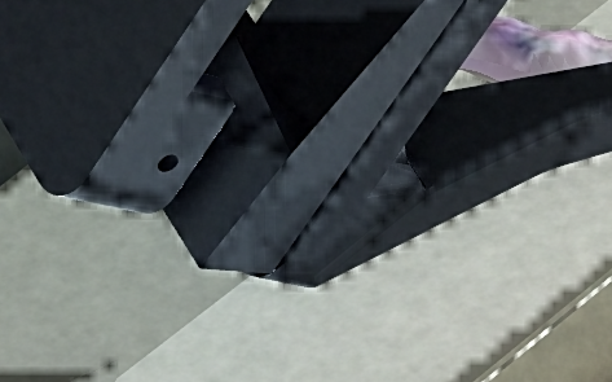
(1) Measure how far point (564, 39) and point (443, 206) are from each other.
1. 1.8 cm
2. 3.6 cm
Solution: 2
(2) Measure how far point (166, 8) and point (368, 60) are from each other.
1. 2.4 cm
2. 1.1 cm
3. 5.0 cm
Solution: 1
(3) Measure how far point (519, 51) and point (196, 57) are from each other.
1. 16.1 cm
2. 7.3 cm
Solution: 2
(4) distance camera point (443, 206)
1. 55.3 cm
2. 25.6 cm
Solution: 1
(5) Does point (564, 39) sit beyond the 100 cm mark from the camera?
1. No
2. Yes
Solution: 1
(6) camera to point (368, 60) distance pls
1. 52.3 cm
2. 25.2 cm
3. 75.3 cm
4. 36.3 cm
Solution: 1
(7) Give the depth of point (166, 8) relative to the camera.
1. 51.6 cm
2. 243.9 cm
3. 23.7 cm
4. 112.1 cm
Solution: 1
